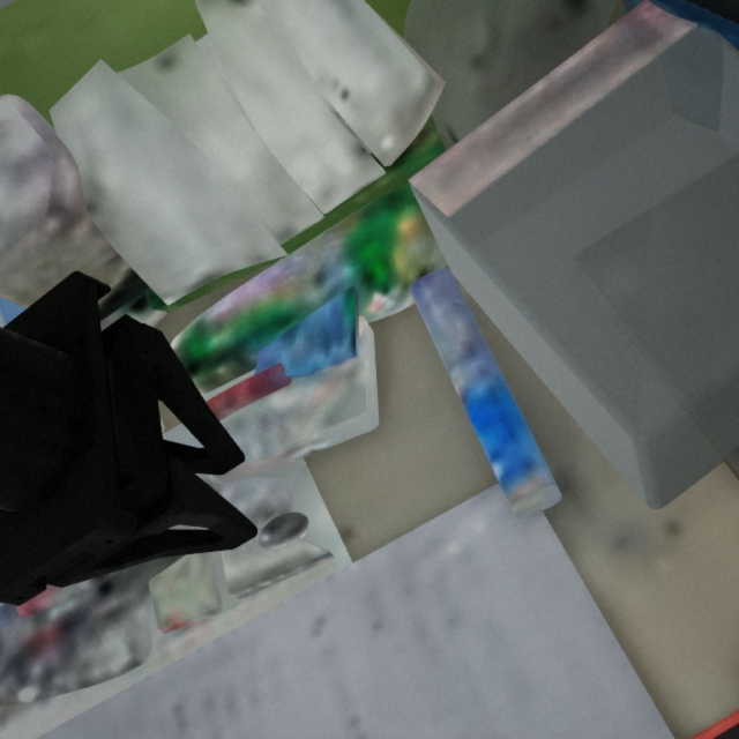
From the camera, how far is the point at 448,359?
1.631 feet

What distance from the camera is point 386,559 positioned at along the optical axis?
1.589 ft

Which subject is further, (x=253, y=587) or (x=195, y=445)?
(x=195, y=445)

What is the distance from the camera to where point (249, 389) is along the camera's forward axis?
0.52 m

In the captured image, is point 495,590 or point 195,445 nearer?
point 495,590

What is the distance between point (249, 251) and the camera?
19.88 inches

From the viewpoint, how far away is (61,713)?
49.9 centimetres

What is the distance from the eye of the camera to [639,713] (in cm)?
42.8

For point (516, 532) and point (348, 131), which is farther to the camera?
point (348, 131)

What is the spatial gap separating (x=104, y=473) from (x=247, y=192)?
15.5cm

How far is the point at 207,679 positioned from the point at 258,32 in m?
0.26

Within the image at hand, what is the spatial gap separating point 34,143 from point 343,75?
12.4cm

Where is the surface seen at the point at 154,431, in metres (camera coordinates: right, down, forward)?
(-0.073, 0.021, 0.426)

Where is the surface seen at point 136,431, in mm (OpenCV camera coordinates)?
(-78, 21, 420)

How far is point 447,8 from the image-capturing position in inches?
21.22

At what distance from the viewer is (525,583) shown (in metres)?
0.46

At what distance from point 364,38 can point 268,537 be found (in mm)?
199

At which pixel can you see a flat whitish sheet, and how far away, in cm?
(184, 644), 49.7 cm
